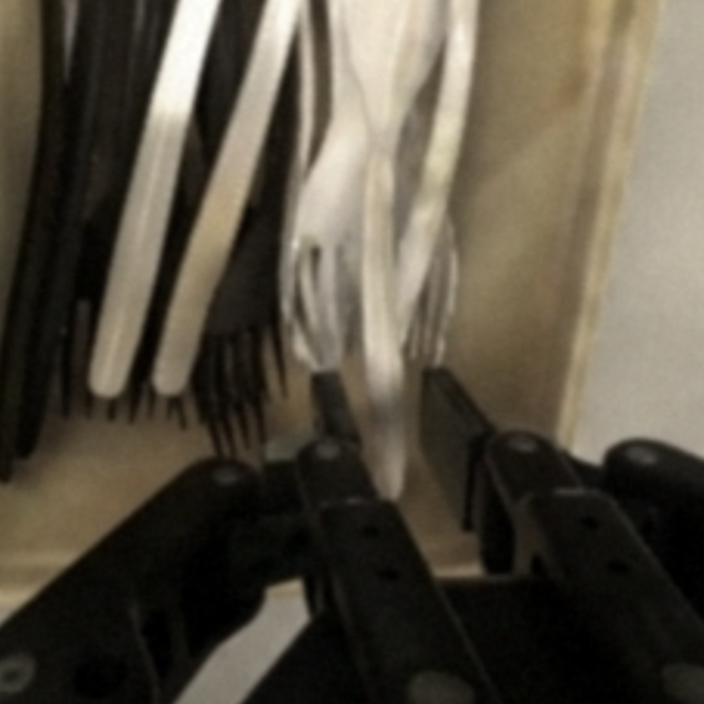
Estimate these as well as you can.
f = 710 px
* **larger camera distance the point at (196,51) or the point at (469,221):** point at (469,221)
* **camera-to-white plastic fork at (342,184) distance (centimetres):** 17
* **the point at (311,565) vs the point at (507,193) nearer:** point at (311,565)
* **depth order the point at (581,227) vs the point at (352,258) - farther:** point at (352,258)
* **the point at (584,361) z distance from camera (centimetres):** 16
